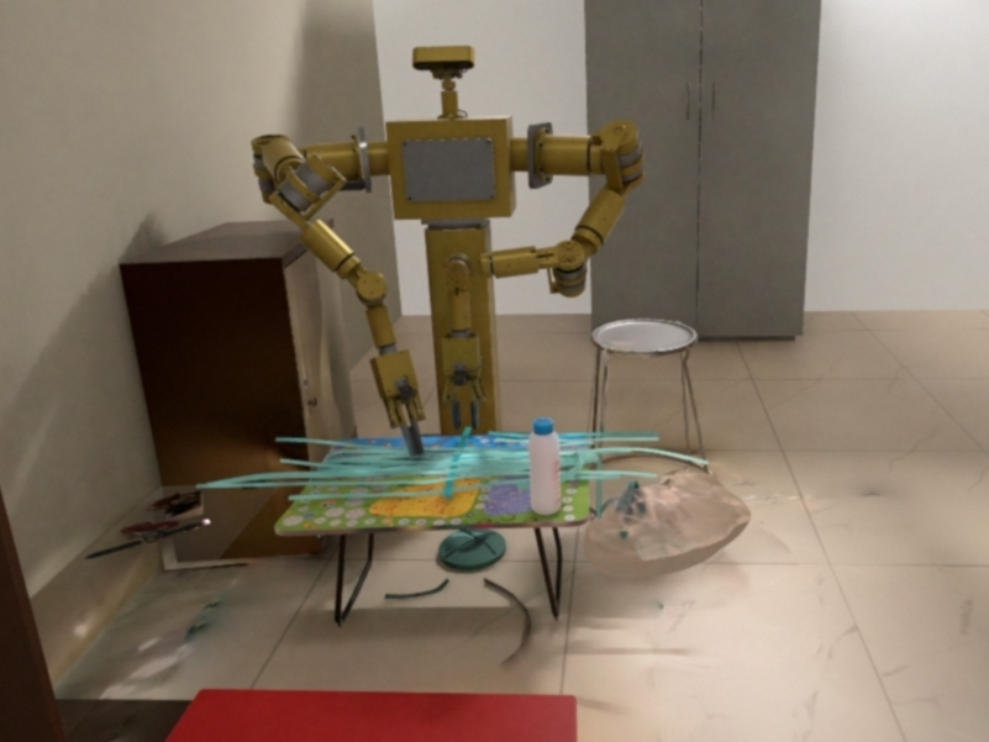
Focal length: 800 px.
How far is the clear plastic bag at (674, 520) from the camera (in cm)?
190.4
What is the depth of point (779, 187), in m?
3.237
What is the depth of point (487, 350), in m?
2.196
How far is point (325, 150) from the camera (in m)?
2.053
